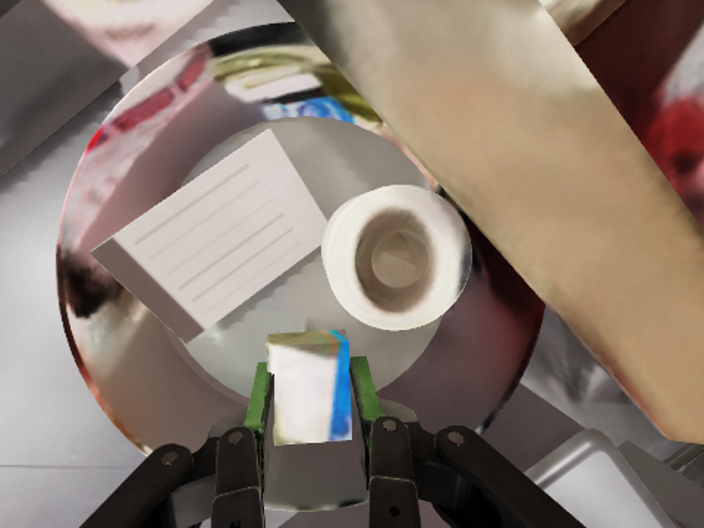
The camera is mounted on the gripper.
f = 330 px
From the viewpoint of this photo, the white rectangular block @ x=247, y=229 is 150 millimetres away.
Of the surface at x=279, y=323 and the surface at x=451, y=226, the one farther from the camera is the surface at x=279, y=323.
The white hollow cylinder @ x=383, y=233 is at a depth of 128 millimetres.
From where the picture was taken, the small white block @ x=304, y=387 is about 140 millimetres away.
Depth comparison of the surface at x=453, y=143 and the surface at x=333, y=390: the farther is the surface at x=333, y=390.
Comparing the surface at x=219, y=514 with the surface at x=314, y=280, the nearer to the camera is the surface at x=219, y=514.
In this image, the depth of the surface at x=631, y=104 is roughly 147 millimetres.
